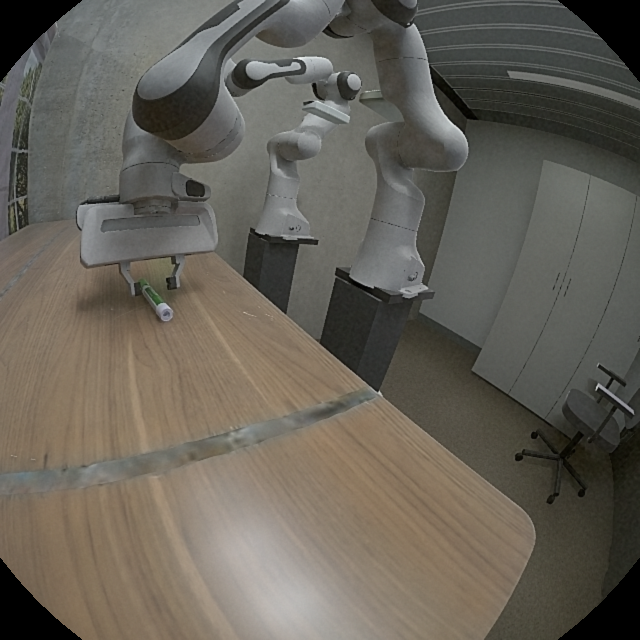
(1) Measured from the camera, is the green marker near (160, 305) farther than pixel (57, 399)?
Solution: Yes.
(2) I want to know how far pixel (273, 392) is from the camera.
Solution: 24 centimetres.
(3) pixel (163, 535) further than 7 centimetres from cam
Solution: Yes.
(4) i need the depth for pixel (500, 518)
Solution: 14 centimetres.
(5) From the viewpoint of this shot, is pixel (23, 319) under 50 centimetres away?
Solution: Yes.
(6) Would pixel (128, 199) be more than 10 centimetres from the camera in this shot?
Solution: Yes.
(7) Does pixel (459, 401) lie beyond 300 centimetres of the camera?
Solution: No.
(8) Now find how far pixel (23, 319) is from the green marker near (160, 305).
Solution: 21 centimetres.
